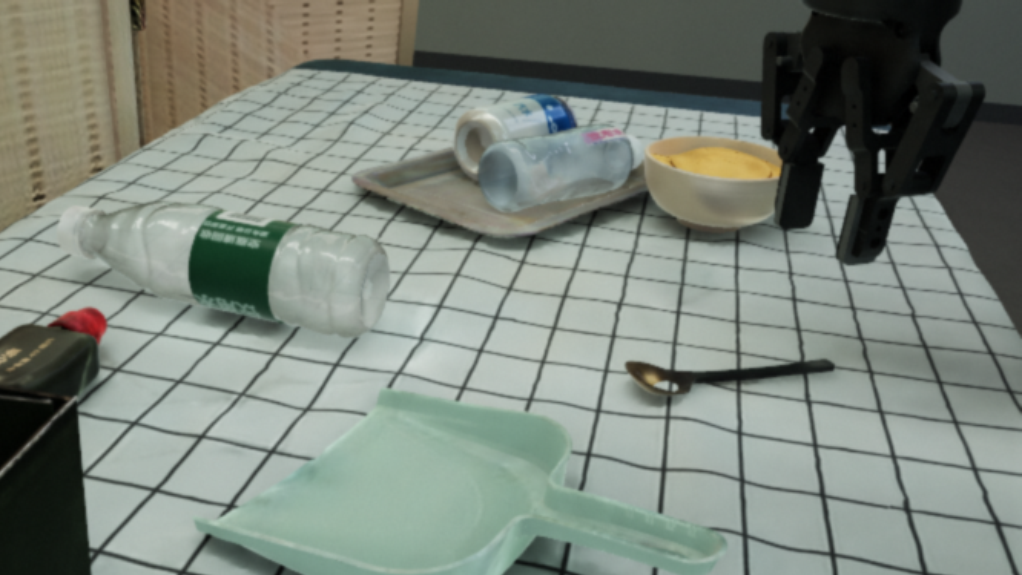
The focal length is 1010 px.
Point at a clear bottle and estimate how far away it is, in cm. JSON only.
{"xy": [177, 258], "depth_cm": 60.0}
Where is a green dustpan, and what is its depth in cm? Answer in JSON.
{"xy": [390, 488], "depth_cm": 46.6}
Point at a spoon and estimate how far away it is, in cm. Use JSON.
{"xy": [651, 371], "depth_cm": 57.4}
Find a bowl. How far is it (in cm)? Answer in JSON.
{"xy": [725, 210], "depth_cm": 75.5}
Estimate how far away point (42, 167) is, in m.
0.92
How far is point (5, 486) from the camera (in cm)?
30.1
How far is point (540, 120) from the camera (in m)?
0.87
